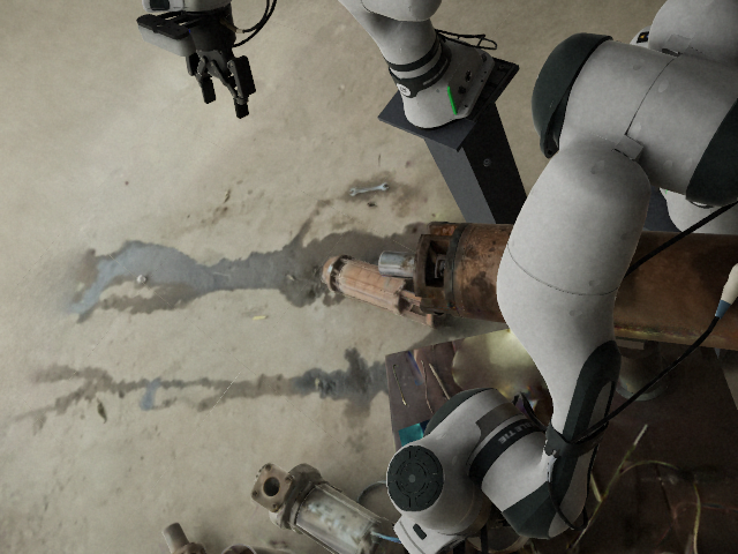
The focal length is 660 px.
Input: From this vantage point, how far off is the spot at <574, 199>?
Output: ~54.5 centimetres
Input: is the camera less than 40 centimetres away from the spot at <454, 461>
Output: no
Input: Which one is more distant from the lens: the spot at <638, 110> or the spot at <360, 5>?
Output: the spot at <360, 5>
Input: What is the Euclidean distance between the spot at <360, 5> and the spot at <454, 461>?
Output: ~83.2 centimetres
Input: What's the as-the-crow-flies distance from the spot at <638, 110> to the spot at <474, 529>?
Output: ~52.6 centimetres
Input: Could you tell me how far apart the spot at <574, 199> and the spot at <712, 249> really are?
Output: ~27.3 centimetres
